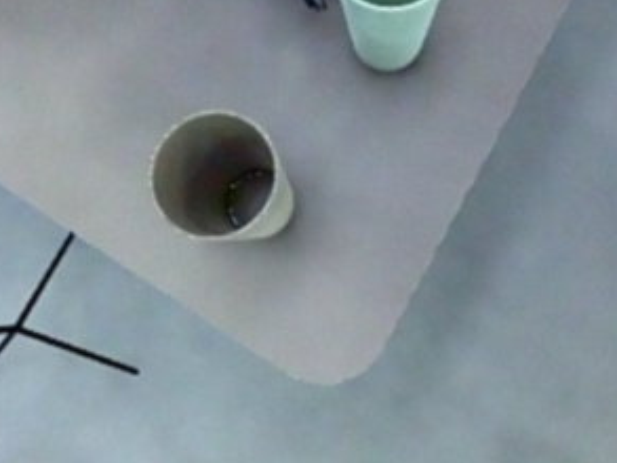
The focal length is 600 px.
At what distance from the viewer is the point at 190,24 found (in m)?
0.578

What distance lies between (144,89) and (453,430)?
3.682ft

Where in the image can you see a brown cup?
[230,177]

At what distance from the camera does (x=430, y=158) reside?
21.41 inches

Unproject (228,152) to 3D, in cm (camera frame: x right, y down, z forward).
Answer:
(-6.5, -6.7, 49.1)

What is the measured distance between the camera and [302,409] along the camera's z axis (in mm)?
1460

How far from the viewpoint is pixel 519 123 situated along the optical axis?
56.90 inches

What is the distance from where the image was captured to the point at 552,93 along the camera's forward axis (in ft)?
4.726

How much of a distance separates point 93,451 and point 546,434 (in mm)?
1018

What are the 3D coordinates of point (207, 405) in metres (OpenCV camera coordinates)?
(-0.231, 0.383, 1.484)

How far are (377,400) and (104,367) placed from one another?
0.647 metres

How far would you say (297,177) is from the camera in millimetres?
556

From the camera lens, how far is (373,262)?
0.544 meters

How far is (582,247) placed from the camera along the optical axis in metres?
1.412
